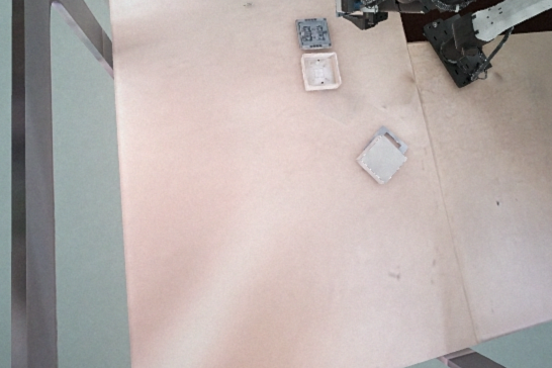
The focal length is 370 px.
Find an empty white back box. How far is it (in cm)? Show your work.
Location: (326, 70)
Edges: (319, 52), (322, 88)
Span in pixels = sqrt((322 - 319)^2 + (88 - 52)^2) = 36 px
True span ≈ 9.5 cm
Depth = focal length * true span / span in pixels = 370 * 9.5 / 36 = 97.6 cm
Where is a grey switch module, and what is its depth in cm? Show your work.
Location: (313, 32)
Edges: (297, 35), (328, 32)
Span in pixels = sqrt((328 - 297)^2 + (35 - 32)^2) = 31 px
True span ≈ 8.3 cm
Depth = focal length * true span / span in pixels = 370 * 8.3 / 31 = 99.1 cm
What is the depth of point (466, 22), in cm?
88.2
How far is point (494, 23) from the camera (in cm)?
82.6
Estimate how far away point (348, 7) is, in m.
0.72
